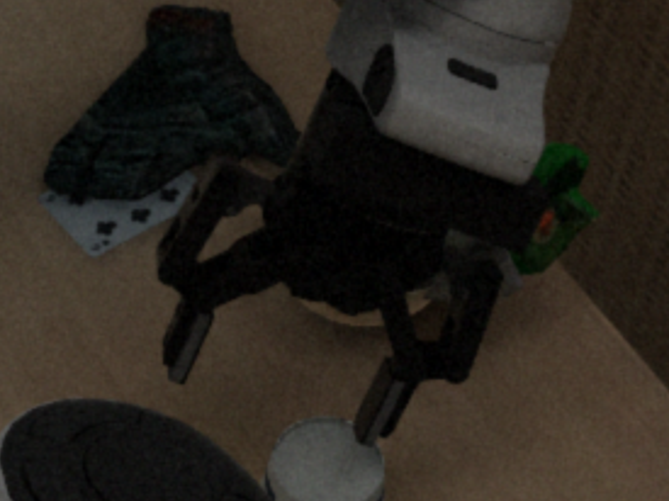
The segment joining the dark crumpled cloth seen at <203, 64> and the surface at <560, 210> has a length of 0.284 m.
The segment joining the playing card seen at <96, 234> and the paper cup seen at <317, 448> has a length of 0.250 m.
The segment joining the surface at <27, 220> and the surface at <487, 353> has a length of 0.276 m.
The segment joining the surface at <171, 49> and the surface at <18, 166> has a length of 0.128 m.
The segment joining the surface at <619, 383> and the surface at <426, 108> has a length of 0.394 m.
The distance from the camera to the playing card seen at <96, 234> comes out to 1.081 m.
The paper cup seen at <317, 448> has a depth from the camera of 0.894 m.
